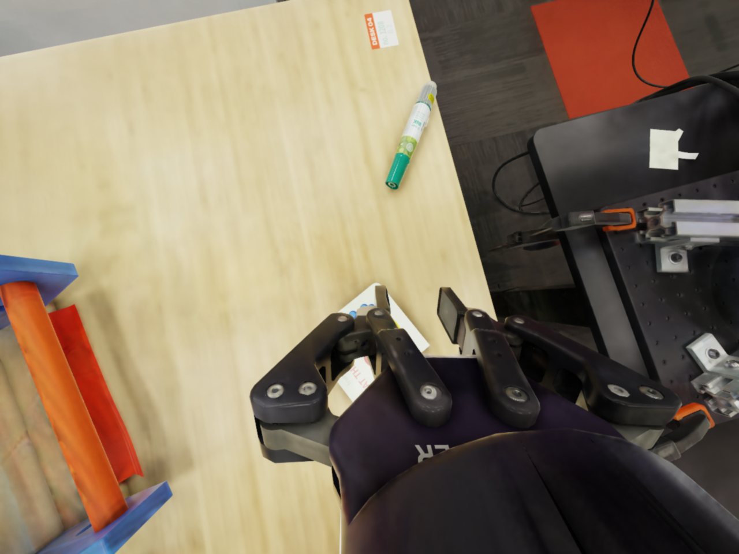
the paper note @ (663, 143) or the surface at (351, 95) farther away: paper note @ (663, 143)
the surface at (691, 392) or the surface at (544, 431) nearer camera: surface at (544, 431)
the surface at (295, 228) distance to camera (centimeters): 28.7
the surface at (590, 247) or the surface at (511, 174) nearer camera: surface at (590, 247)
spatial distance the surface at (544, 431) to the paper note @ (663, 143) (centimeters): 55.2
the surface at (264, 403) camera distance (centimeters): 7.3
